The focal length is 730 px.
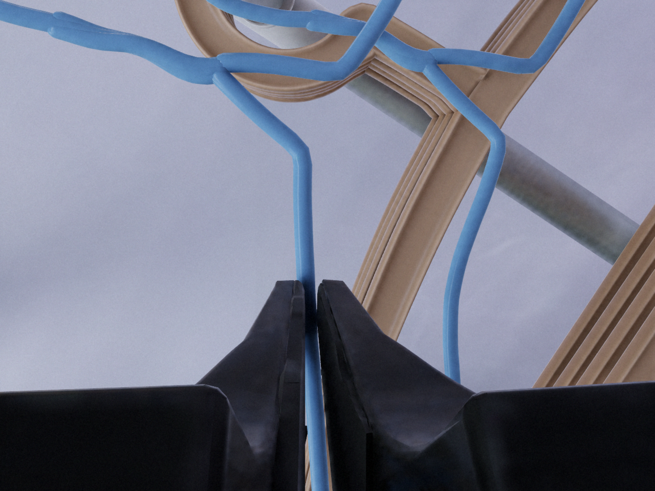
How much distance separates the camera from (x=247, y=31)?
0.710 m

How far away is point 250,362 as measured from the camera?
3.80 inches

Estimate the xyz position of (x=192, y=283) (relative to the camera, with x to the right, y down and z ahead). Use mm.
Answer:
(-145, 40, 787)

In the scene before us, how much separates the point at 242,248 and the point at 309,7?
46.7 cm

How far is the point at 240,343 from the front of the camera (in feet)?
0.345

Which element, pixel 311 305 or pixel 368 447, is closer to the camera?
pixel 368 447

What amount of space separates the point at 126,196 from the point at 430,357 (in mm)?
363

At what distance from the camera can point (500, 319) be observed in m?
0.768

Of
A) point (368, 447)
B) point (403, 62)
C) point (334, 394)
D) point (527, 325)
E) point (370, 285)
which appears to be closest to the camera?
point (368, 447)

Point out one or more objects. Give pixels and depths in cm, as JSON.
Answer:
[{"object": "blue hanger", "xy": [295, 147], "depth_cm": 14.6}]

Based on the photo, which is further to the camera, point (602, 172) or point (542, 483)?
point (602, 172)

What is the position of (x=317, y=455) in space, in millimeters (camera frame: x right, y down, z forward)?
(-2, 45, 156)

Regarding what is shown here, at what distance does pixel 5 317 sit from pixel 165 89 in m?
0.319

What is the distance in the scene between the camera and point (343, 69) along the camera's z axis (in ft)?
0.478

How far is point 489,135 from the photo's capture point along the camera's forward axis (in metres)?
0.183

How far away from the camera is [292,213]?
75.6 centimetres

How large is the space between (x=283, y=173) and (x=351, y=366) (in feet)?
2.157

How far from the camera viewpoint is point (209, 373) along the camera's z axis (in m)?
0.094
